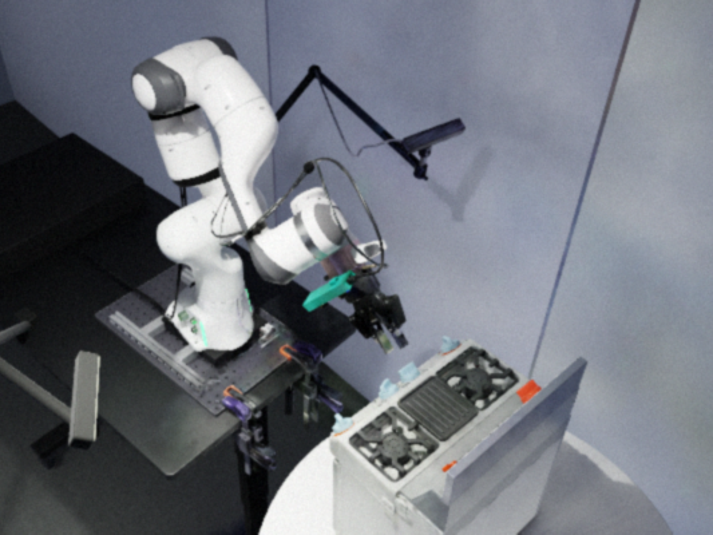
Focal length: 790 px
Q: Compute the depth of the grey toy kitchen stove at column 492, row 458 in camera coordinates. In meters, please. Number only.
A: 1.3
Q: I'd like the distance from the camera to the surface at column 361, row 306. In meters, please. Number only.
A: 1.6
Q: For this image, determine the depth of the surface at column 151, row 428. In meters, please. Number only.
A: 1.7
